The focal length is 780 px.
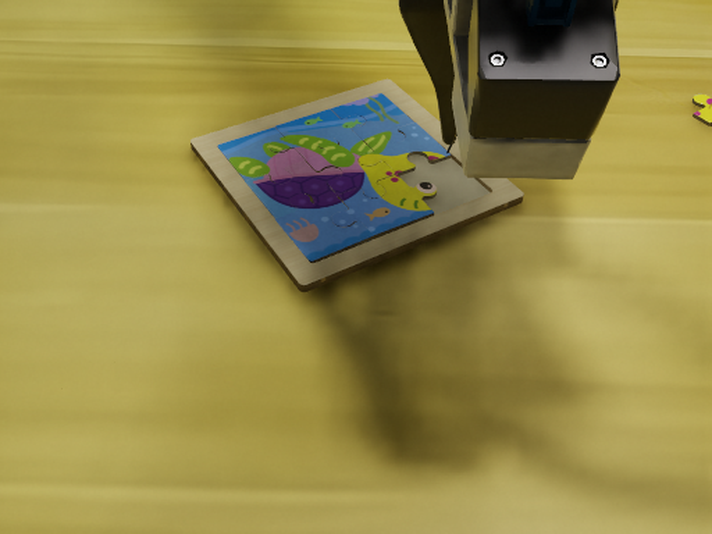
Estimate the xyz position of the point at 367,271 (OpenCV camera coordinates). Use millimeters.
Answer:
(5, 2, 306)

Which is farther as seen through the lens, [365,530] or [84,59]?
[84,59]

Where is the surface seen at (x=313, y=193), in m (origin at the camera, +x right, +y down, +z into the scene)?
(-0.018, -0.031, 0.332)

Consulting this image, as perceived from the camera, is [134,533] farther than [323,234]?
No

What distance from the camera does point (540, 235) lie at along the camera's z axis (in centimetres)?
32.4

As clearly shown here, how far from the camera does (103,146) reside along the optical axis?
1.185ft

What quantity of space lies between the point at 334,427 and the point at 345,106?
181 millimetres

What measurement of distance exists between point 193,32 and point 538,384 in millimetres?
286

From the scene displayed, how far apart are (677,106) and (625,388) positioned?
190 millimetres

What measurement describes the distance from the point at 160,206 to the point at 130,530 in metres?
0.147

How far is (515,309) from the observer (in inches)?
11.57

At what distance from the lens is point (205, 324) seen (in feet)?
0.936

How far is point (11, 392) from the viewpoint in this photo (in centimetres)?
26.2

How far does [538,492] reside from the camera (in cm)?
24.0

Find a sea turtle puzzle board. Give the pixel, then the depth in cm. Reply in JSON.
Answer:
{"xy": [487, 198], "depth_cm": 33.3}

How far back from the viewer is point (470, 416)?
259 millimetres

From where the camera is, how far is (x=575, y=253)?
1.038ft

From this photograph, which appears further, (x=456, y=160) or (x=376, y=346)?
(x=456, y=160)
